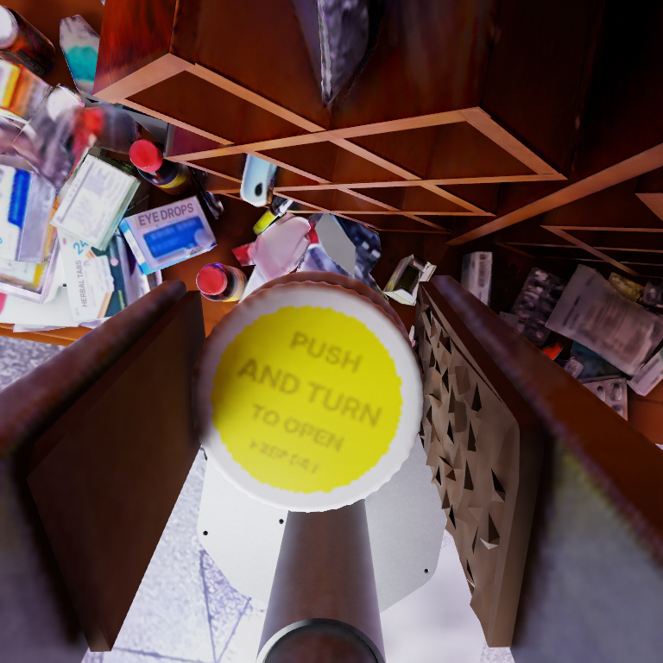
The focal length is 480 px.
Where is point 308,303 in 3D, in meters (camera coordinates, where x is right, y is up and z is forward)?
(-0.003, 0.004, 0.074)

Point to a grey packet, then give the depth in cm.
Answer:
(594, 297), 58.5 cm

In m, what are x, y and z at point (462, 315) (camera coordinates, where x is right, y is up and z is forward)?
(0.017, 0.002, 0.064)

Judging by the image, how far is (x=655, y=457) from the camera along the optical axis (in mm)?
33

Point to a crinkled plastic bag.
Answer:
(73,135)

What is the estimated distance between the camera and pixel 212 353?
2.94 inches

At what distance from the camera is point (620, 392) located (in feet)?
1.973

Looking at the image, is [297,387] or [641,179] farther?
[641,179]

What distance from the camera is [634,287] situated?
601 mm

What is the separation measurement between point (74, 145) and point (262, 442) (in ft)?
1.844

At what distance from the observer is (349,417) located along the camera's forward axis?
7.6 centimetres

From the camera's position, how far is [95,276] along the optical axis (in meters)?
0.544

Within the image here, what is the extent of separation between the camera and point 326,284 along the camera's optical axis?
7.5cm

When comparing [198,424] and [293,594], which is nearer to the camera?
[198,424]

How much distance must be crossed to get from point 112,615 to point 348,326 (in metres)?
0.046

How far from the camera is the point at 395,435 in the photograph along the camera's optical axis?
7.6cm

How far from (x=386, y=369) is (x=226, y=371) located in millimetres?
25

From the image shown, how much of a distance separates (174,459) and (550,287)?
2.012 ft

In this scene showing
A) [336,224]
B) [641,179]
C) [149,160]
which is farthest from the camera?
[336,224]
